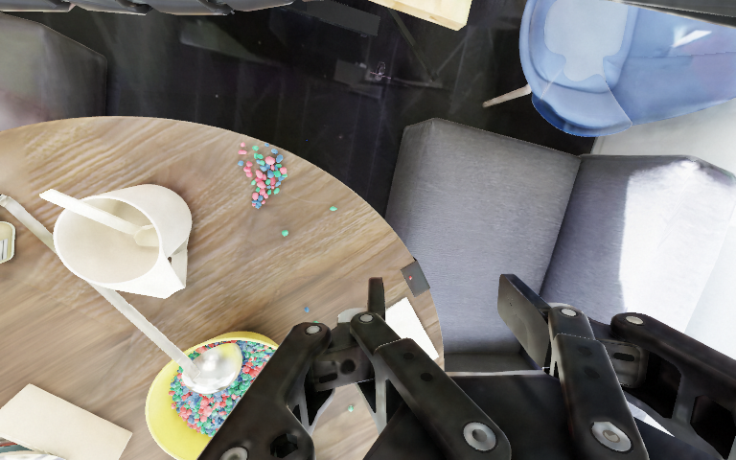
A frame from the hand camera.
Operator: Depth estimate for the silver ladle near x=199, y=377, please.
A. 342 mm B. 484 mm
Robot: A
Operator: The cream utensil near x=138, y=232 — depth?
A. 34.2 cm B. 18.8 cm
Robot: A
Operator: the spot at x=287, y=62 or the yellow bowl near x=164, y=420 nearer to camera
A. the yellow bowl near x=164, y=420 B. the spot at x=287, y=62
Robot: A
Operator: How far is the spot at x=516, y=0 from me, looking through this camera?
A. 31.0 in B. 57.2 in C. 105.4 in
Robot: B
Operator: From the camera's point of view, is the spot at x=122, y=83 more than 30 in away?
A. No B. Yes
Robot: B
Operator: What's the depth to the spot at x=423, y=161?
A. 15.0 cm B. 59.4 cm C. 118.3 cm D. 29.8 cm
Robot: C
